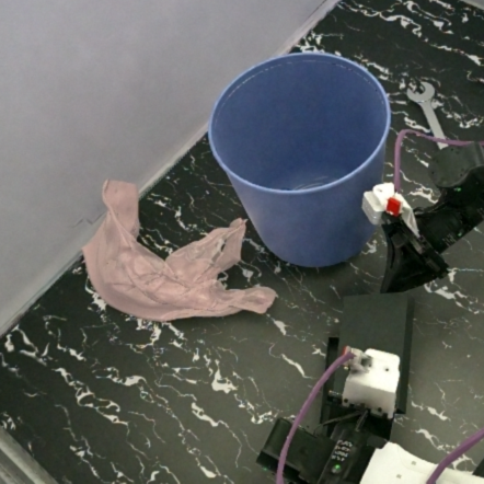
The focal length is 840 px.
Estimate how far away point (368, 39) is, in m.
1.561
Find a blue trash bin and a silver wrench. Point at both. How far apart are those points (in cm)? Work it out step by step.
Blue trash bin: at (295, 151), depth ≈ 135.2 cm
Silver wrench: at (426, 101), depth ≈ 144.9 cm
Gap in the image plane ≈ 24.9 cm
Depth gap = 144.9 - 135.2 = 9.7 cm
Straight-line distance = √(gap in the image plane² + depth gap²) = √(24.9² + 9.7²) = 26.7 cm
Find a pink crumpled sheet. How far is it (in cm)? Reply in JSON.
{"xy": [198, 262], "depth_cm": 128.2}
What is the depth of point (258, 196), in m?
1.114
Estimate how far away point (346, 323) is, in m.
1.155
